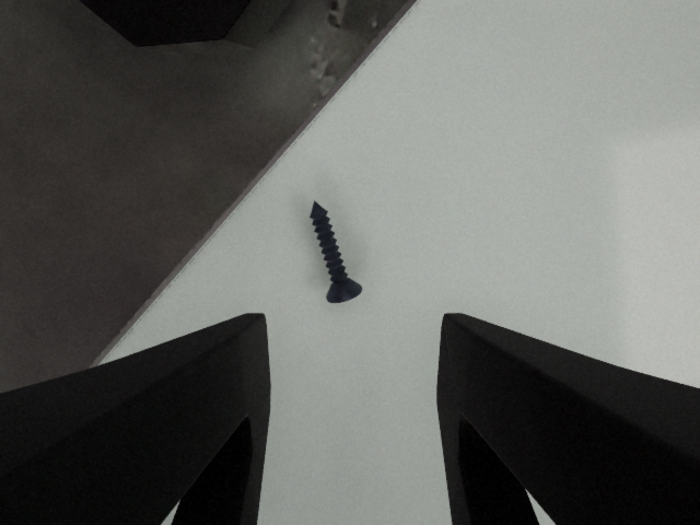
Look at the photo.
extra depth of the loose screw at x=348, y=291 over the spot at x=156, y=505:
66 mm
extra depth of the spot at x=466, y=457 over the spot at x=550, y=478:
25 mm
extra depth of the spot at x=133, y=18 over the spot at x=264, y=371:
463 mm
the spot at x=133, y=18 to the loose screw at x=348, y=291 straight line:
539 mm
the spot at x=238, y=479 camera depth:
60 mm
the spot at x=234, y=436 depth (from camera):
62 mm
